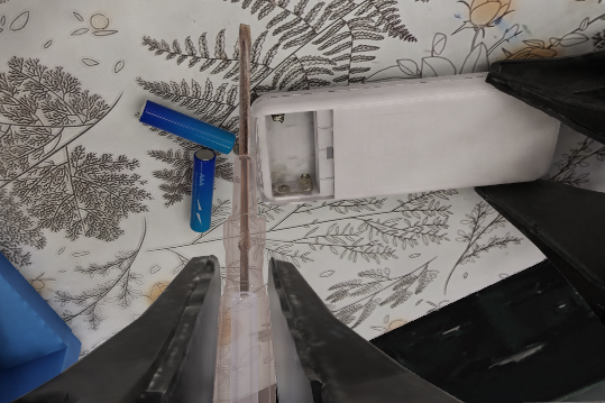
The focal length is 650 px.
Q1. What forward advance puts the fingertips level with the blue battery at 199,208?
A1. 110 mm.

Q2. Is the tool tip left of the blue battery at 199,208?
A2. No.

